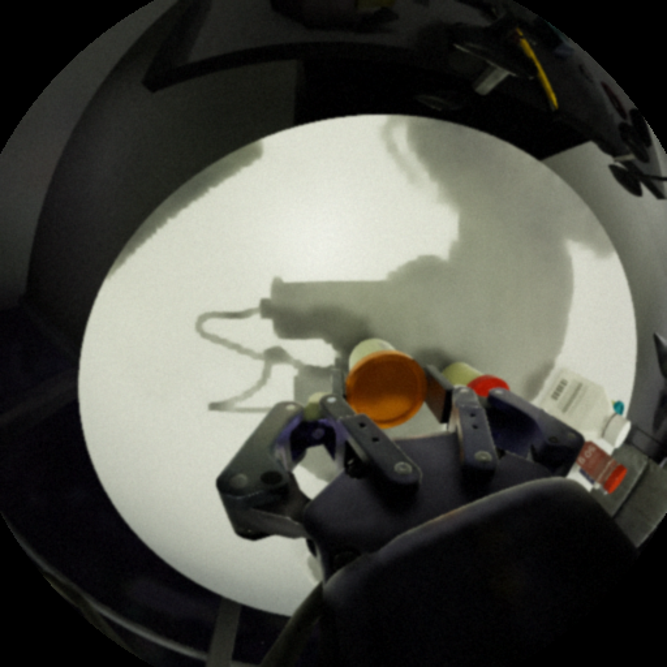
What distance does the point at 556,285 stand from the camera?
20.4cm

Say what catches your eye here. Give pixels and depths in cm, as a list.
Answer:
- brown bottle [585, 460]: 22.3 cm

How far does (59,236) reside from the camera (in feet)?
2.552

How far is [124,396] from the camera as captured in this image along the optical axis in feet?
0.716

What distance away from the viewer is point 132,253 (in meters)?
0.185

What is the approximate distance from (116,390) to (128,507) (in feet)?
0.818

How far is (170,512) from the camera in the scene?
0.263 meters

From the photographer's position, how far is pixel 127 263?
187 mm

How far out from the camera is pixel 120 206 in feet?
2.580

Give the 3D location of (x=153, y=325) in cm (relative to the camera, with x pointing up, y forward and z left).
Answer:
(0.8, 20.2, 16.7)

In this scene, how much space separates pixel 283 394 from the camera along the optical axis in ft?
0.721

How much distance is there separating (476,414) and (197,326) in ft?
0.694

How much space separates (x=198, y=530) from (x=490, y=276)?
489mm

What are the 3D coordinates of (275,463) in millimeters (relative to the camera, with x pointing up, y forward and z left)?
(-42, 75, 19)

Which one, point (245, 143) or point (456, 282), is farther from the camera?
point (245, 143)

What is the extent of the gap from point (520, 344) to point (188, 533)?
514mm

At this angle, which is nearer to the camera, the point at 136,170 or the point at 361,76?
the point at 361,76

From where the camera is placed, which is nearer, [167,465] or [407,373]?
[407,373]
